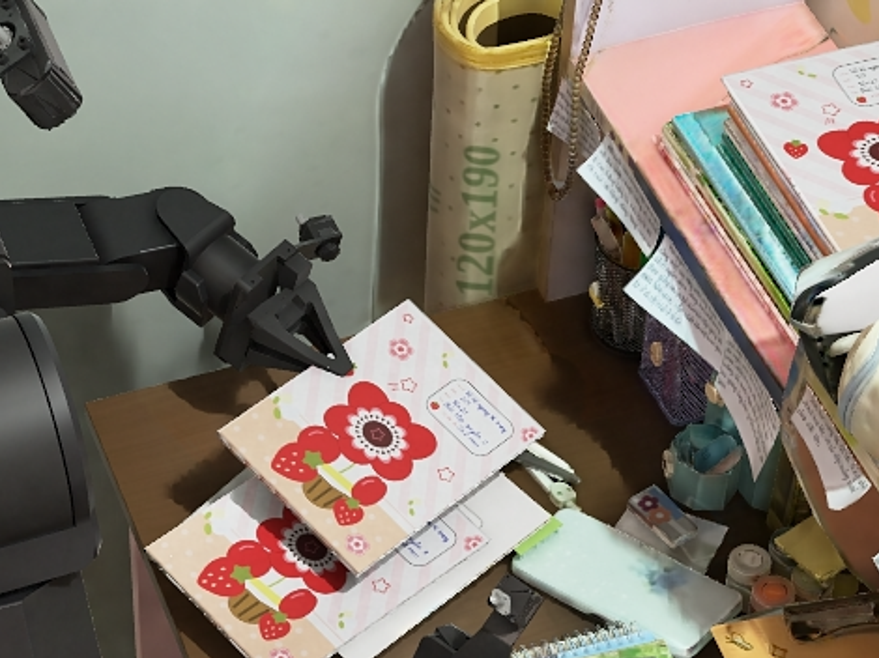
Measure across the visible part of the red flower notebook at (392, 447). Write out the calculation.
True size ≈ 14.0 cm
Endpoints: (337, 375), (441, 512)
Size in pixels = √((441 - 337)² + (512 - 375)²) = 172 px
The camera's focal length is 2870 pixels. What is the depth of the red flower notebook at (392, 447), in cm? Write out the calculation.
Distance = focal length × true size / size in pixels = 2870 × 14.0 / 172 = 233.6 cm
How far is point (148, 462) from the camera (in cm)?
231.9
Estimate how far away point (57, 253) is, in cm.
219.7
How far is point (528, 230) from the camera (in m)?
2.425
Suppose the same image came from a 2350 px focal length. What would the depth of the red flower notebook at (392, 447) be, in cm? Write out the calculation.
Distance = focal length × true size / size in pixels = 2350 × 14.0 / 172 = 191.3 cm
